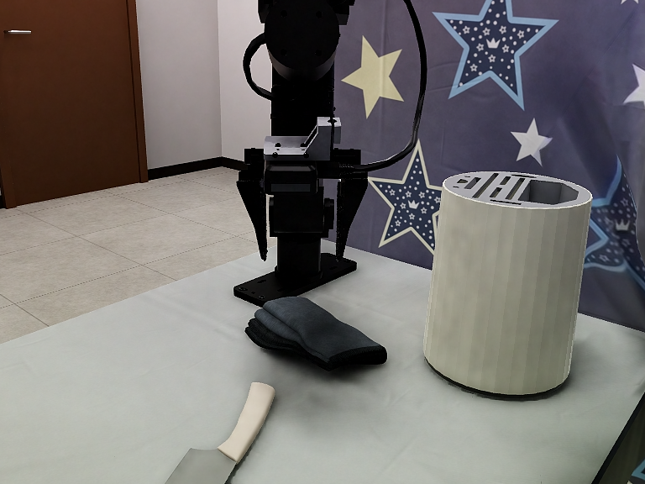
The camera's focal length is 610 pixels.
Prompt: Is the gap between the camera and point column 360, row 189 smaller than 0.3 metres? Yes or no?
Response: no

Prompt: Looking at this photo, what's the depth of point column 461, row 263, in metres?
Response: 0.60

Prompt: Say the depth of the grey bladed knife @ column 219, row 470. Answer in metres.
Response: 0.50

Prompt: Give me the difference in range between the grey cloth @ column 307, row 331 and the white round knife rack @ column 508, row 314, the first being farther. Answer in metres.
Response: 0.09

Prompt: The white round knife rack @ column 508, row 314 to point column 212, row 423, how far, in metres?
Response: 0.30

